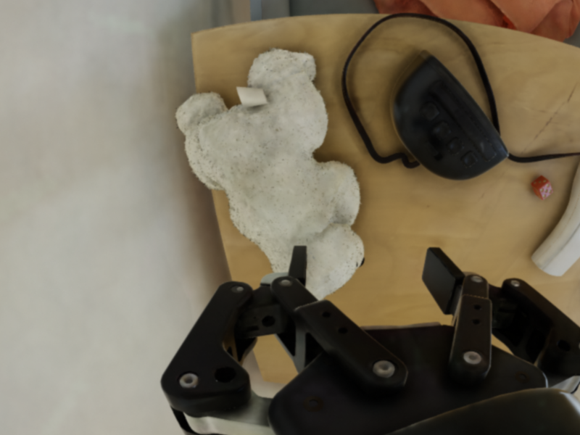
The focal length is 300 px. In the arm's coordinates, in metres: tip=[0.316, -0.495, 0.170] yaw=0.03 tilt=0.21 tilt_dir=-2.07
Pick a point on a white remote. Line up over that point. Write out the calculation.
White remote: pixel (578, 226)
Spot straight below the gripper: (361, 189)
Gap right in the picture: about 0.219 m
Gap up in the picture: about -0.003 m
Picture right, in the arm's axes = (cos(yaw), sin(yaw)) = (cos(0.03), sin(0.03)) = (1.000, 0.030)
Picture up, in the arm's axes = (-sin(yaw), cos(yaw)) = (-0.030, 1.000)
Move = gap right * picture right + gap up * picture up = 0.219 * (1.000, 0.030) + (-0.003) * (-0.030, 1.000) = (0.219, 0.004) m
Goal = tip + move = (0.316, -0.495) + (0.219, 0.004) = (0.535, -0.491) m
Distance to move = sqrt(0.219^2 + 0.004^2) = 0.219 m
Lined up to begin with (within 0.02 m)? 0.219 >= 0.02, so no
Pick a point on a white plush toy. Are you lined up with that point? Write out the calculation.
White plush toy: pixel (270, 113)
Spot straight below the gripper: (361, 189)
Gap right in the picture: about -0.064 m
Gap up in the picture: about 0.072 m
Picture right, in the arm's axes = (cos(yaw), sin(yaw)) = (cos(0.03), sin(0.03)) = (1.000, 0.030)
Picture up, in the arm's axes = (-sin(yaw), cos(yaw)) = (-0.030, 1.000)
Move = gap right * picture right + gap up * picture up = -0.064 * (1.000, 0.030) + 0.072 * (-0.030, 1.000) = (-0.066, 0.070) m
Goal = tip + move = (0.316, -0.495) + (-0.066, 0.070) = (0.250, -0.425) m
Distance to move = sqrt((-0.066)^2 + 0.070^2) = 0.096 m
Lined up (within 0.02 m)? 0.096 >= 0.02, so no
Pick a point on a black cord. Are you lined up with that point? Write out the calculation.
Black cord: pixel (359, 128)
Spot straight below the gripper: (361, 189)
Gap right in the picture: about -0.006 m
Gap up in the picture: about 0.054 m
Picture right, in the arm's axes = (cos(yaw), sin(yaw)) = (cos(0.03), sin(0.03)) = (1.000, 0.030)
Picture up, in the arm's axes = (-sin(yaw), cos(yaw)) = (-0.030, 1.000)
Move = gap right * picture right + gap up * picture up = -0.006 * (1.000, 0.030) + 0.054 * (-0.030, 1.000) = (-0.008, 0.054) m
Goal = tip + move = (0.316, -0.495) + (-0.008, 0.054) = (0.308, -0.441) m
Distance to move = sqrt((-0.008)^2 + 0.054^2) = 0.055 m
Lined up (within 0.02 m)? 0.055 >= 0.02, so no
